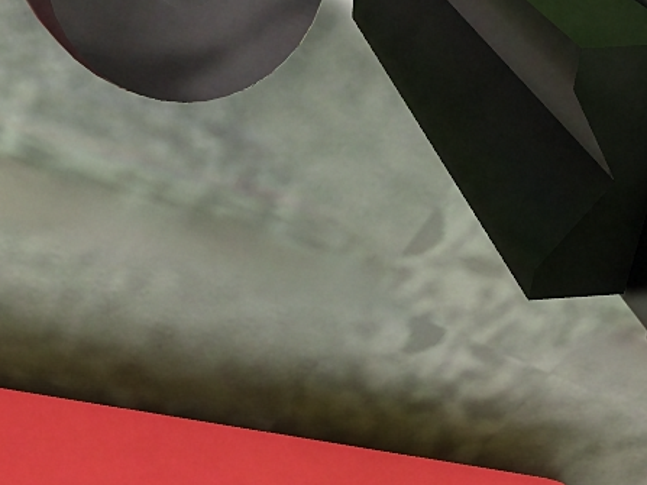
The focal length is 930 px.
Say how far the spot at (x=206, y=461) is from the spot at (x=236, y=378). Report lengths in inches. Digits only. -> 0.8
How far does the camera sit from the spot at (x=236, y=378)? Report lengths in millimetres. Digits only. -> 205
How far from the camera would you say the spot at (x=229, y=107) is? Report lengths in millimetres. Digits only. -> 171
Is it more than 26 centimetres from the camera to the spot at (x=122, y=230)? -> no
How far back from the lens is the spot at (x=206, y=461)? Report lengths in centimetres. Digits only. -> 19.7
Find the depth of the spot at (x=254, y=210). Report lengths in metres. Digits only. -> 0.184
